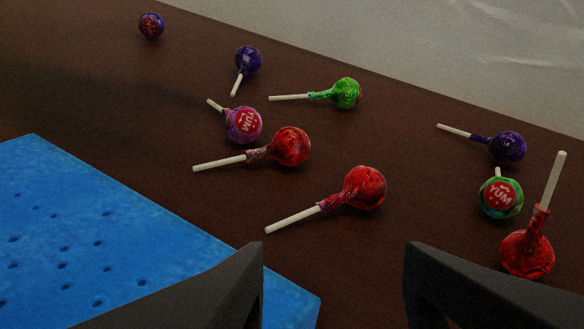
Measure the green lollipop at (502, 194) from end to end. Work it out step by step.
True size ≈ 2.6 cm
Edges: (488, 214), (514, 179)
Size in the image = √((514 - 488)² + (214 - 179)²) = 44 px
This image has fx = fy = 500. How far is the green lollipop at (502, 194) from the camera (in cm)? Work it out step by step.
Depth = focal length · true size / size in the image = 500 · 2.6 / 44 = 29.5 cm
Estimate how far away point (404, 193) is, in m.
0.324
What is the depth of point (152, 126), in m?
0.354
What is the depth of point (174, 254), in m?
0.214
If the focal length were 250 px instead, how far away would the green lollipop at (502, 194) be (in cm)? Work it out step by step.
Depth = focal length · true size / size in the image = 250 · 2.6 / 44 = 14.8 cm
